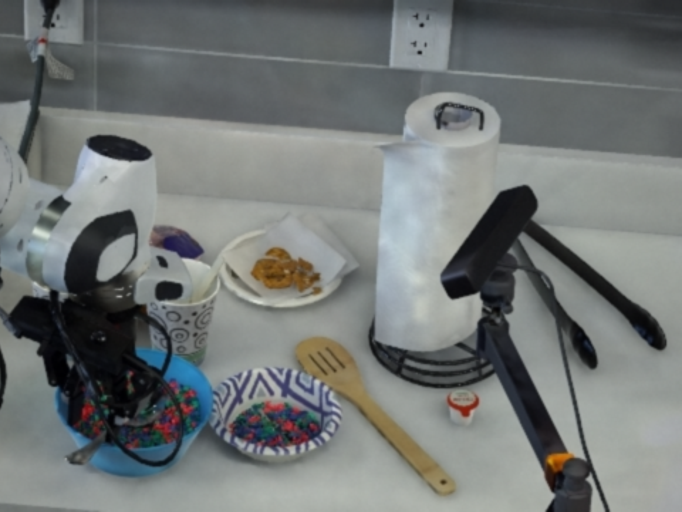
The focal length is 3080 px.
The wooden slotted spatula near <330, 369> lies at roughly 3.6 m from the camera.
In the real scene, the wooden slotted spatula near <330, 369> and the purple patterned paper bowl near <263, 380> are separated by 0.1 m, point to point.
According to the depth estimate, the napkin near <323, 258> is 3.7 m from the camera.
